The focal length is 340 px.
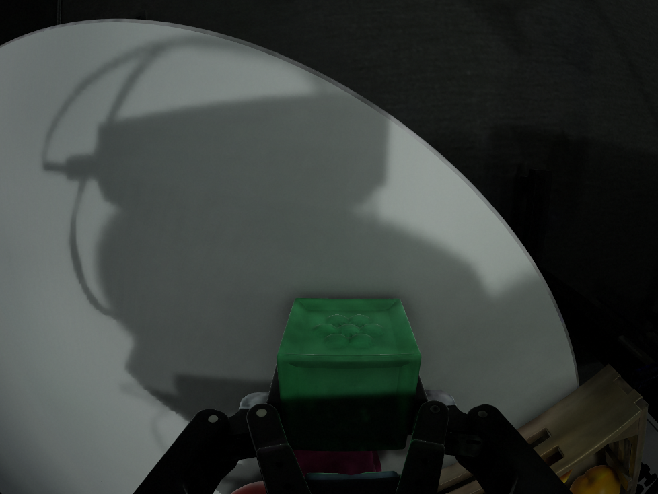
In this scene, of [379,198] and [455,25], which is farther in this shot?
[455,25]

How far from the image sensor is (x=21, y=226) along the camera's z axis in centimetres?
16.2

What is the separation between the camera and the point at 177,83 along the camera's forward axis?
0.14 metres

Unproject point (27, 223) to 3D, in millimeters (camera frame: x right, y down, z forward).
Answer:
(-200, -15, 161)

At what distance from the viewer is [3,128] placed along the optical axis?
5.59 inches

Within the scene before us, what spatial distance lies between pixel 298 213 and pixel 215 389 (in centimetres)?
12.3

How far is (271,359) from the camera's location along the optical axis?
0.18 metres

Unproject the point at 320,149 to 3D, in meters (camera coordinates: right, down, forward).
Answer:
(-0.004, -0.044, 0.150)

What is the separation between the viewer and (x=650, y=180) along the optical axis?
0.83m

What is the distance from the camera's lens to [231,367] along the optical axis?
0.18m

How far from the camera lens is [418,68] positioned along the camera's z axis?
0.79 m

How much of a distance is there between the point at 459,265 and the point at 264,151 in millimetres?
112

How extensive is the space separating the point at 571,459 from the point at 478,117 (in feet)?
2.84

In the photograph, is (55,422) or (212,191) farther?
(55,422)

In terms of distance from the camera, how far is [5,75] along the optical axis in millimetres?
131

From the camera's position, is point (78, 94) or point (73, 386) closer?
point (78, 94)

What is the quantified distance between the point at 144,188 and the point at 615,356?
0.72 metres

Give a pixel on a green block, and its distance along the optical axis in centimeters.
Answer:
(336,398), 12.6 centimeters
